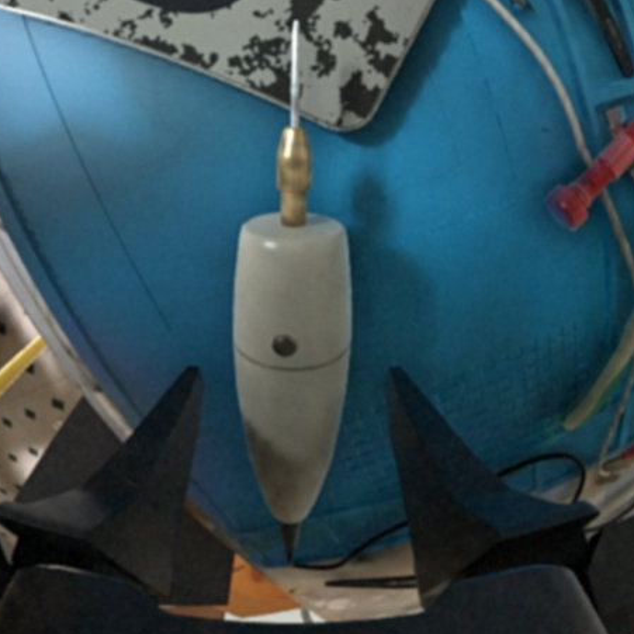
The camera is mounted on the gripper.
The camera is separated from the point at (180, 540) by 254mm.
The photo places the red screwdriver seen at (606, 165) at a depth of 104mm.
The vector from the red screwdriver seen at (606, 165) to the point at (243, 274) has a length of 123mm.
